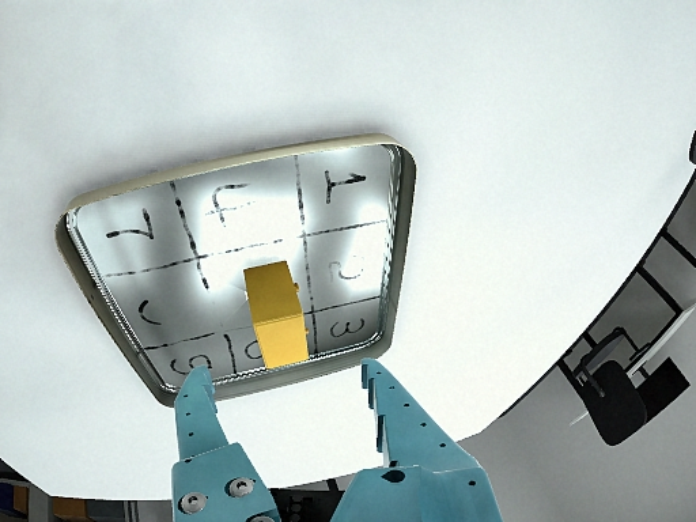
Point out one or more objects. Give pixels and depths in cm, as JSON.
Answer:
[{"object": "yellow block", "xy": [277, 325], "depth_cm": 15.8}]

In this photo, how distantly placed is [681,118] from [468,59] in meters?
0.317

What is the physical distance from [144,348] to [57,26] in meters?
0.186

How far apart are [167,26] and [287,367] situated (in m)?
0.229

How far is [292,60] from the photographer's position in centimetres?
12.3

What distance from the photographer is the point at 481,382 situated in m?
0.447

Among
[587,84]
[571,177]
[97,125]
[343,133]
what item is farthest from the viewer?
[571,177]

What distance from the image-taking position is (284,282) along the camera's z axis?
0.174 m

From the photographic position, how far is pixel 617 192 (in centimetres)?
26.6

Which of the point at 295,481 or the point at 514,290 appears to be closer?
the point at 514,290

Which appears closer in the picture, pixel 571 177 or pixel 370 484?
pixel 370 484

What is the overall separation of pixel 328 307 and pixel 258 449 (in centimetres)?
24.5

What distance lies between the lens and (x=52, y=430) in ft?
0.733

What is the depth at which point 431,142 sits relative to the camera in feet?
0.559

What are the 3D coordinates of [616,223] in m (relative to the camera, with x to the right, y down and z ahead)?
(0.292, -0.041, 0.304)

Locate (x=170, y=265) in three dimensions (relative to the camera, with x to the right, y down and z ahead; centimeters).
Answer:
(-9.0, 0.2, 16.4)

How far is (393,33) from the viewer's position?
12.7 cm

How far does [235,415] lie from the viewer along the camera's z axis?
0.941 feet
